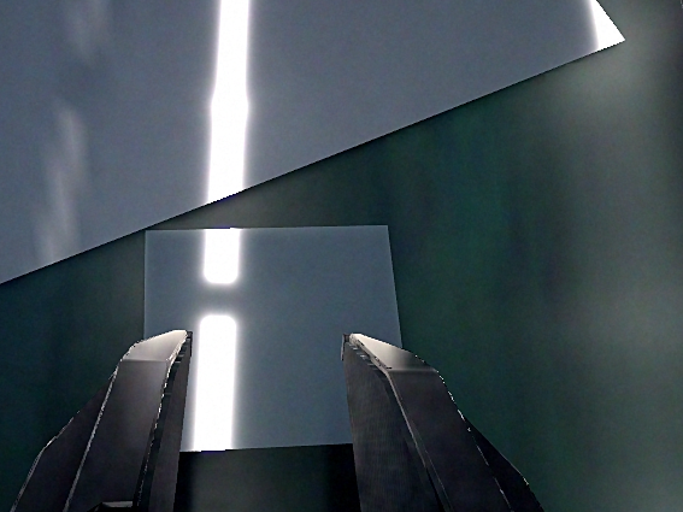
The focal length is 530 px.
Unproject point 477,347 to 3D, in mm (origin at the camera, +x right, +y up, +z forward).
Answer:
(32, -23, 140)

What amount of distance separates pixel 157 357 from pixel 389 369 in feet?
0.109

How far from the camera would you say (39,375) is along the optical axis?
4.48 inches

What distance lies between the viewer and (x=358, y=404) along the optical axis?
0.091m

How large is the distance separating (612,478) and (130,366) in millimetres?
120

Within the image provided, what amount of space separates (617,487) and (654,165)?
0.088 m

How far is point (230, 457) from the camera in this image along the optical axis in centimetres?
11.9

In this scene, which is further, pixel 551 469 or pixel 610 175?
pixel 610 175

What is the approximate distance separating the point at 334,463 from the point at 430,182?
0.077 meters

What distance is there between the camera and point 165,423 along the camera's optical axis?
62 millimetres

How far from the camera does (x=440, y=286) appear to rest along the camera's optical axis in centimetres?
14.2

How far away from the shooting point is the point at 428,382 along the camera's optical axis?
74 mm

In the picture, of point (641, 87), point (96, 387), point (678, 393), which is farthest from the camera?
point (641, 87)

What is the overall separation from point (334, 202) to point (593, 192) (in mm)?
72

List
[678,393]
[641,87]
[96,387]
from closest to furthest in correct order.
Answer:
[96,387], [678,393], [641,87]

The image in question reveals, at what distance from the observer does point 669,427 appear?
0.144 metres

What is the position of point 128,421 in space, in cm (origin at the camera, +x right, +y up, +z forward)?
(-2.5, -1.9, 5.9)

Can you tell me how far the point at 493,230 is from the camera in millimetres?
150

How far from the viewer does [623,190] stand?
0.533 ft

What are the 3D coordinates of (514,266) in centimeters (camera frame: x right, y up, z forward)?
(4.4, -0.3, 14.8)

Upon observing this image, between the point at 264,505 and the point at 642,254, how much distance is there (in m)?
0.118

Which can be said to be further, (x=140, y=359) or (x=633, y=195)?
(x=633, y=195)

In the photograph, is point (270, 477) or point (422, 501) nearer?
point (422, 501)
